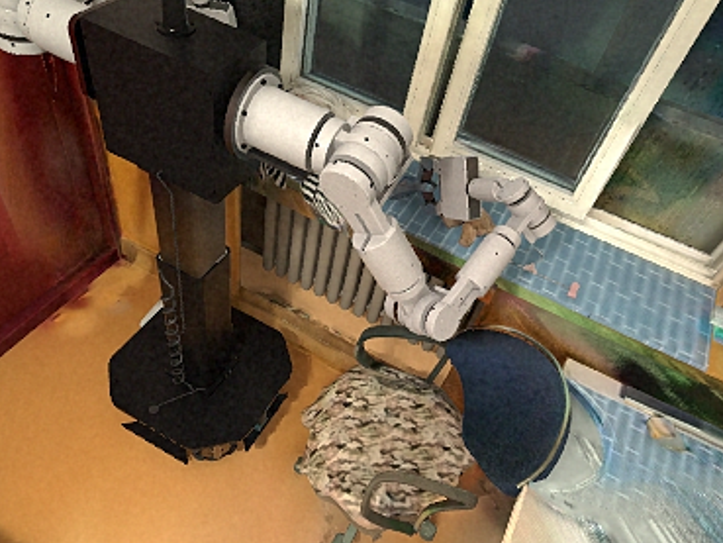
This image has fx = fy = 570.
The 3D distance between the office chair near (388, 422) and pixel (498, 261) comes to 0.72 meters.
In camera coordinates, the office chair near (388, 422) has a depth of 1.71 meters.
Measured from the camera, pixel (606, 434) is 1.49 meters away.
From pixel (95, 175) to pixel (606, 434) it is 1.90 meters.
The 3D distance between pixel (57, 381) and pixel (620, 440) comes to 1.82 meters.
